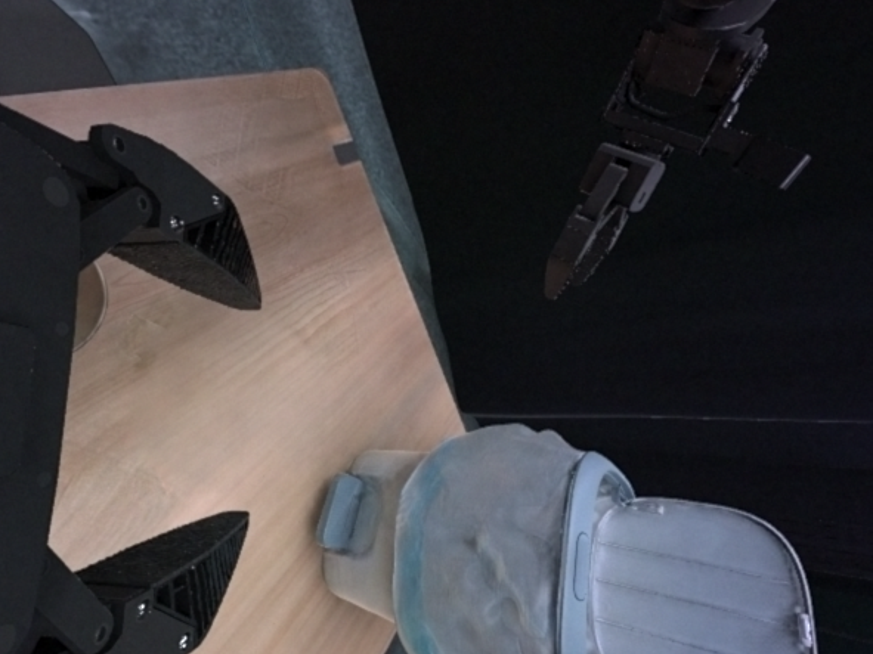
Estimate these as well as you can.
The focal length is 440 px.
Input: Vertically, in the tool's frame, how far is it from the tool tip's line to the whitish container at (471, 477)? Answer in a sentence.
Output: That's 5.5 cm down, gripper frame.
Input: Vertically, in the tool's frame, how far is it from the tool tip's line to the spot at pixel (650, 585)? Answer in a sentence.
Output: That's 15.6 cm down, gripper frame.
Input: Vertically, in the tool's frame, how far is it from the tool tip's line to the spot at pixel (745, 639)? Answer in a sentence.
Output: That's 18.3 cm down, gripper frame.
Input: Vertically, in the tool's frame, how far is it from the tool tip's line to the spot at pixel (367, 510)? Answer in a sentence.
Output: That's 9.8 cm down, gripper frame.
